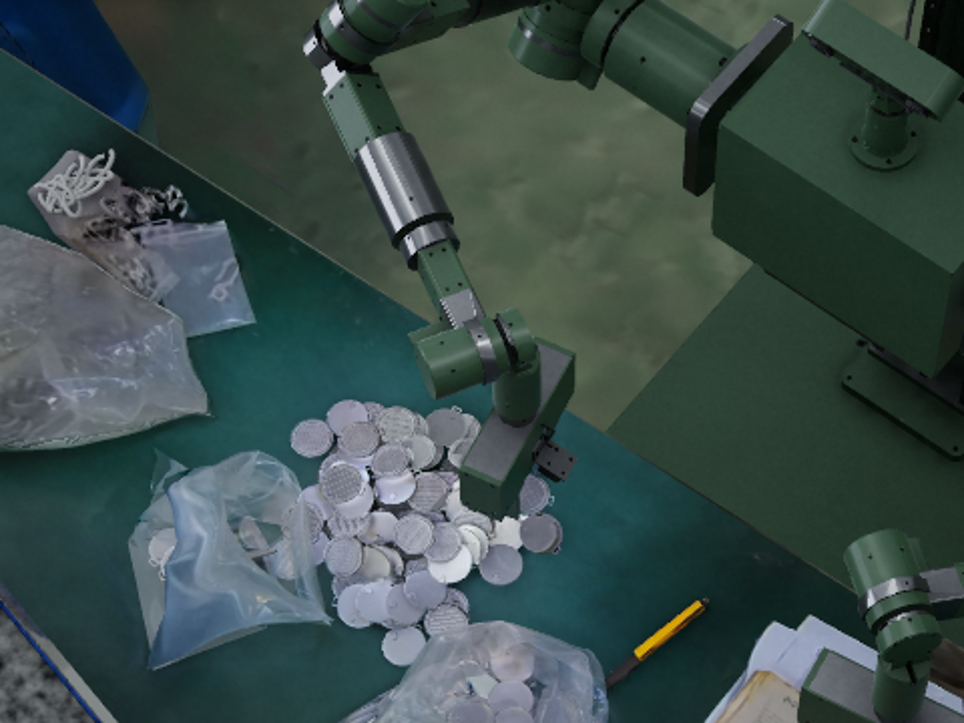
**Is the flat bag @ (217, 294) more than 0.5 feet in width? Return a boolean.**
false

**need distance the metal disc @ (348, 547) to the flat bag @ (217, 294)**
1.0 feet

**Could you estimate how far the metal disc @ (348, 547) is from the camera?**
11.2 feet

